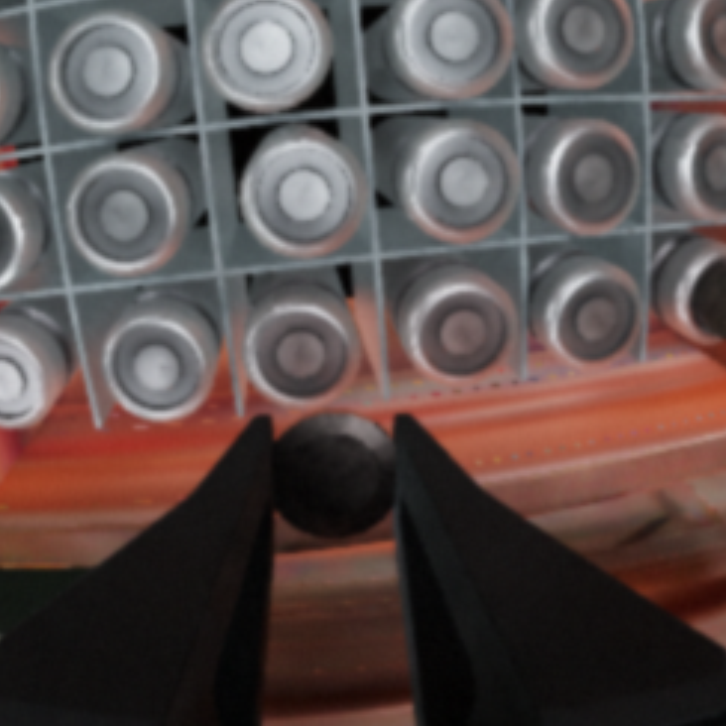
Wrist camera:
Query: Assess if point (93,456) is at a larger distance from the camera than the dark cap @ (352,459).
Result: yes
Query: Find the distance between point (718,150) and the camera.
Result: 17.3 centimeters
Query: How far away from the viewer does point (182,468) sit?
Result: 21.8 centimeters
